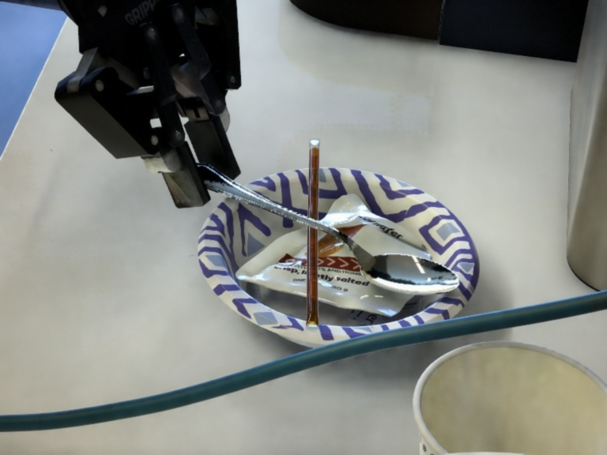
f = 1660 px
Question: Please determine how far apart the sealed plastic honey straw at pixel (311, 286) and the spot at (294, 34) are.
Answer: My estimate is 32.5 cm.

Question: Measure the silver spoon at pixel (420, 272) to the blue cable at pixel (497, 322), straight line.
Answer: I get 17.7 cm.

Question: What's the difference between how far the silver spoon at pixel (420, 272) is and how far the blue cable at pixel (497, 322) is from the camera?
Answer: It's 17.5 cm farther away.

Question: If you measured from the camera, would the spot at (562, 170) or the sealed plastic honey straw at pixel (311, 286) be closer?
Answer: The nearer one is the sealed plastic honey straw at pixel (311, 286).

